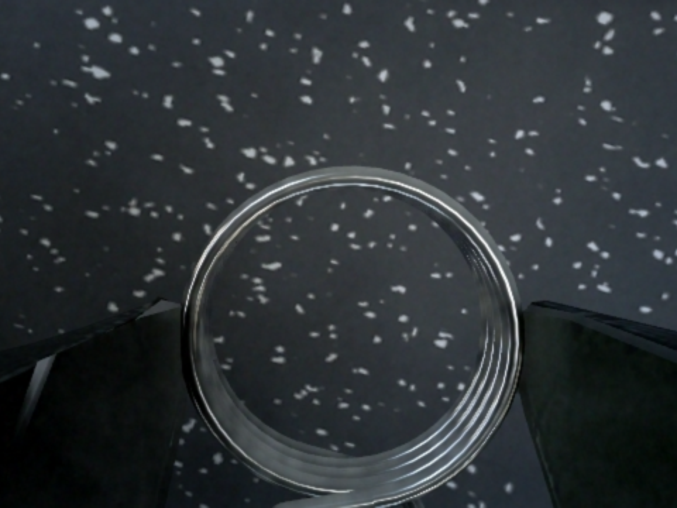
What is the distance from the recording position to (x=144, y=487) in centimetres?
8.4

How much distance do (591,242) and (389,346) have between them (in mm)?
95

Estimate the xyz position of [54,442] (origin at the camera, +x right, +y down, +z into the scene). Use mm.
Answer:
(-26, 17, 56)

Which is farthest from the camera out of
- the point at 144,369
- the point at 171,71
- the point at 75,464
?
the point at 171,71

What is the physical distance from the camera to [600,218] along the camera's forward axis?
266mm

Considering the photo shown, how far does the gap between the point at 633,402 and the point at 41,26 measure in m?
0.252

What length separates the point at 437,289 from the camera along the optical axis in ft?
0.872

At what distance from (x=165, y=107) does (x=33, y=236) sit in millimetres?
76

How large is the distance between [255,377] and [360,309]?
5.3 centimetres

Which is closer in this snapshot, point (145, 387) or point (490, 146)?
point (145, 387)

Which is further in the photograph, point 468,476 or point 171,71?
point 468,476

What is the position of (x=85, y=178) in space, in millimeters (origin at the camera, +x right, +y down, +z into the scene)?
(-103, -31, 252)

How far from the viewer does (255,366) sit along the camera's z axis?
0.872ft

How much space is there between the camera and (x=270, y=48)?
0.819ft

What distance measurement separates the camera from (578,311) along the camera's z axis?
95 mm

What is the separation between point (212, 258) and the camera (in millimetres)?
103

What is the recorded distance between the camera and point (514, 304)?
0.104m
